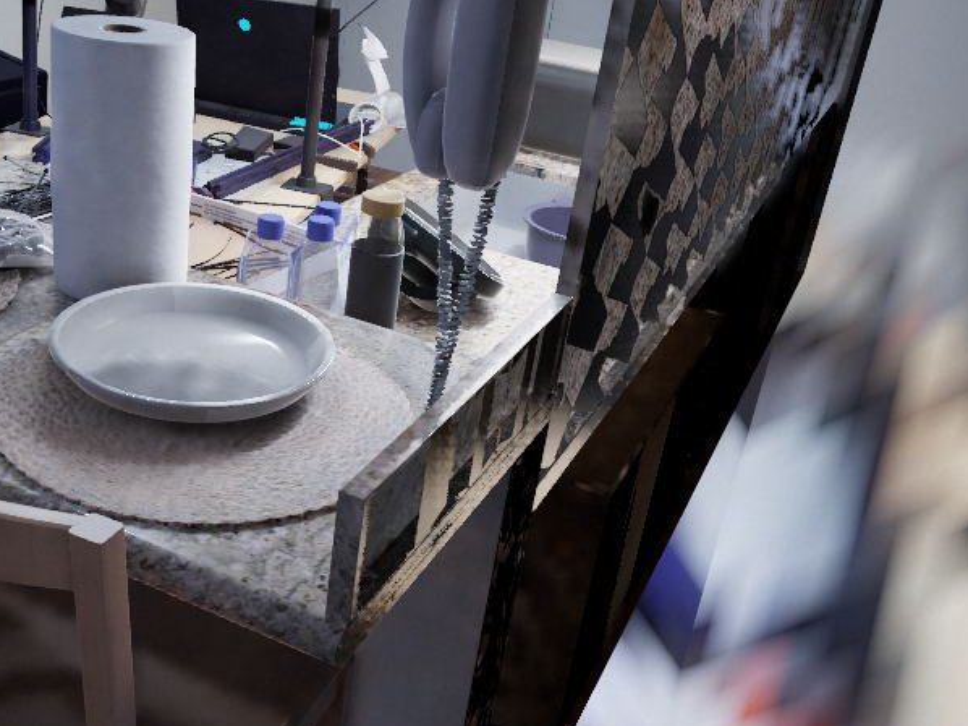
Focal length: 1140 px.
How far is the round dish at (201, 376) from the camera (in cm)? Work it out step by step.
Physical size ≈ 26.5 cm
Edges: (50, 352), (335, 352)
Size in pixels = 335 - 50 = 285 px
Distance from the camera = focal length × physical size / size in pixels = 1140 × 26.5 / 285 = 106.0 cm
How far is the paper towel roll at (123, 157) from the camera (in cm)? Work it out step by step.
Physical size ≈ 14.8 cm
Edges: (50, 157), (192, 157)
Size in pixels = 192 - 50 = 142 px
Distance from the camera = focal length × physical size / size in pixels = 1140 × 14.8 / 142 = 118.8 cm
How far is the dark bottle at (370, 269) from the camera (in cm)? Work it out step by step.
Physical size ≈ 6.2 cm
Edges: (349, 267), (401, 273)
Size in pixels = √((401 - 349)² + (273 - 267)²) = 52 px
Distance from the camera = focal length × physical size / size in pixels = 1140 × 6.2 / 52 = 135.9 cm
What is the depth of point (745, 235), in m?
2.738
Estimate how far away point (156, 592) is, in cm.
128.9
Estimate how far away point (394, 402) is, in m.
1.099
